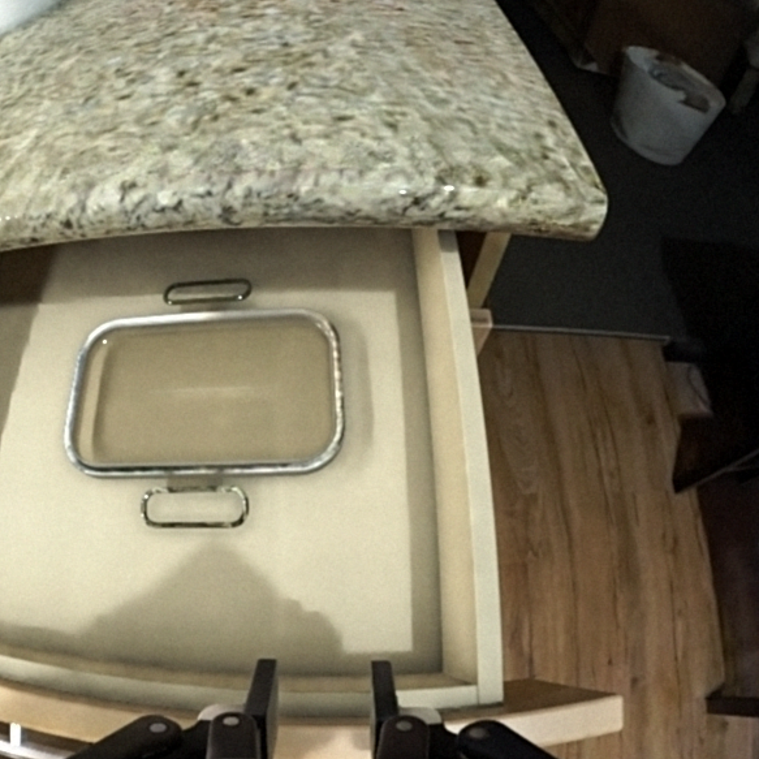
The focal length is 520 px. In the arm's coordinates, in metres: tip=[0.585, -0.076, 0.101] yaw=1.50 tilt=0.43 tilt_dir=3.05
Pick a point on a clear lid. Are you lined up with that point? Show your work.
Clear lid: pixel (294, 339)
Spot straight below the gripper: (325, 663)
Gap right in the image ≈ -0.023 m
Gap up in the image ≈ 0.208 m
Image right, in the arm's axes = (cos(yaw), sin(yaw)) = (cos(1.50), sin(1.50)) = (0.071, 0.997)
Image up, in the arm's axes = (-sin(yaw), cos(yaw)) = (-0.997, 0.071)
Move = gap right × image right + gap up × image up = -0.023 × (0.071, 0.997) + 0.208 × (-0.997, 0.071) = (-0.209, -0.008) m
New position = tip + move = (0.585, -0.076) + (-0.209, -0.008) = (0.376, -0.084) m
Distance to move = √((-0.209)² + (-0.008)²) = 0.209 m
Lined up (within 0.02 m)? 0.209 ≥ 0.02, so no
